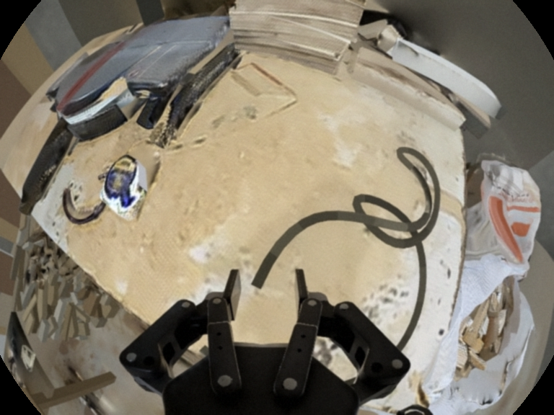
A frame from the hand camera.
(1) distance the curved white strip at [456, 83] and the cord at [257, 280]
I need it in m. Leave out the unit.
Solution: 0.445
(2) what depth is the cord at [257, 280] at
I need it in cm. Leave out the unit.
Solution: 17.9
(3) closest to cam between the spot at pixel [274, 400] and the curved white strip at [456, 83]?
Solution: spot at pixel [274, 400]
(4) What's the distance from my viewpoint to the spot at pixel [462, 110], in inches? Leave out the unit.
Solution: 10.3
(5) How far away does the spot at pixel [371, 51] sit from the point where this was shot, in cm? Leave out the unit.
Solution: 28.6
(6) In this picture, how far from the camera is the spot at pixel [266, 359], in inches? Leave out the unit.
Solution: 3.2
